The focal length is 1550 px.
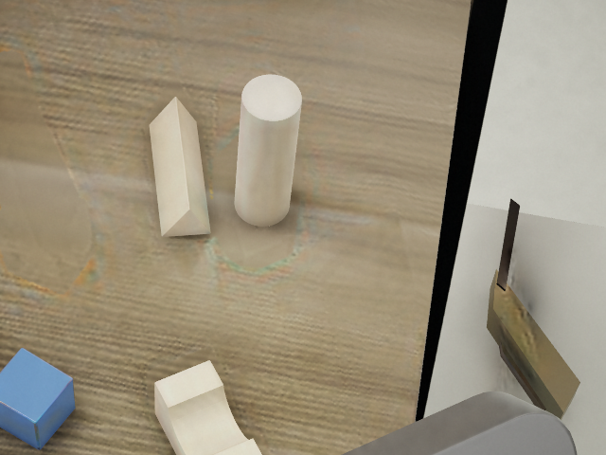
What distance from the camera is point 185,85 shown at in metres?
0.866

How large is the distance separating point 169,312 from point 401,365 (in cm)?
11.9

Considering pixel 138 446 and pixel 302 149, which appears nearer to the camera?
pixel 138 446

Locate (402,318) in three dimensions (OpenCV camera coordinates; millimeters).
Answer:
(51, 47, 791)

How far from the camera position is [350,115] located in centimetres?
86.3

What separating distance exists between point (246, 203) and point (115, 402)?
0.126 m

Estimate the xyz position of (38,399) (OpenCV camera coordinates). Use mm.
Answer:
(-122, 79, 717)

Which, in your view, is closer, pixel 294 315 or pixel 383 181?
pixel 294 315

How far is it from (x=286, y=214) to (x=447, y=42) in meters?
0.157

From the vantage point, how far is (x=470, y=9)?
93.2 centimetres

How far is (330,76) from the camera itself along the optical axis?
0.878 metres

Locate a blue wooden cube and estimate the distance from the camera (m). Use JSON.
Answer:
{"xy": [25, 389], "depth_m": 0.720}

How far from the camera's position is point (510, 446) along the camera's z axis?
1.156ft

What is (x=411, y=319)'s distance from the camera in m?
0.791

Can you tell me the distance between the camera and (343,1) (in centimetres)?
91.1

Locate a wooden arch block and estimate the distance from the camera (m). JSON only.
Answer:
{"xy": [191, 400], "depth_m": 0.723}

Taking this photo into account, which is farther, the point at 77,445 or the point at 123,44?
the point at 123,44

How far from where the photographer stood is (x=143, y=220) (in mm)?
813

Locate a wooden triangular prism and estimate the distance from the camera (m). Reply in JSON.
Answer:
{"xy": [165, 132], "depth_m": 0.830}

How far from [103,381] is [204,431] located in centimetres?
6.4

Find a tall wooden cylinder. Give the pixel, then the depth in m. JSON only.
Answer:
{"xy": [265, 105], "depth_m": 0.746}
